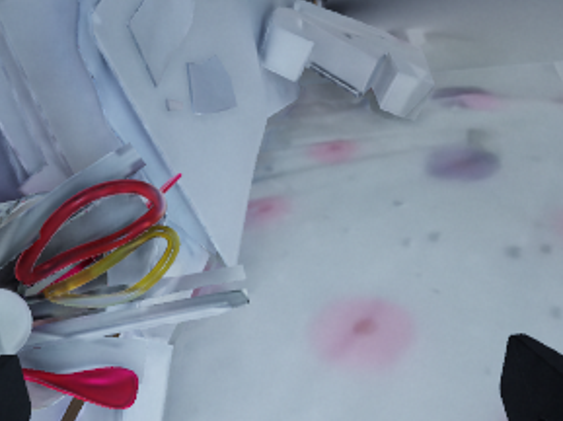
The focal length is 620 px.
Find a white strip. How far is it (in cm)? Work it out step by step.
Pixel: (53, 349)
Opposite edges: (128, 310), (141, 383)
Size in pixels = √((141 - 128)² + (383 - 310)²) = 74 px
True size ≈ 4.6 cm
Depth = focal length × true size / size in pixels = 620 × 4.6 / 74 = 38.5 cm
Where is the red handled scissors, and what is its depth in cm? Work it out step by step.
Pixel: (41, 271)
Opposite edges: (15, 275), (163, 226)
Size in pixels = √((163 - 15)² + (275 - 226)²) = 156 px
True size ≈ 9.3 cm
Depth = focal length × true size / size in pixels = 620 × 9.3 / 156 = 37.0 cm
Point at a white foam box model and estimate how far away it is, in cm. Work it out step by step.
Pixel: (353, 67)
Opposite edges: (266, 28), (432, 91)
Size in pixels = √((432 - 266)² + (91 - 28)²) = 178 px
True size ≈ 26.0 cm
Depth = focal length × true size / size in pixels = 620 × 26.0 / 178 = 90.6 cm
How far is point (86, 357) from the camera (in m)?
0.378
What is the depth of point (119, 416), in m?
0.508
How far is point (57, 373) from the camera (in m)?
0.372
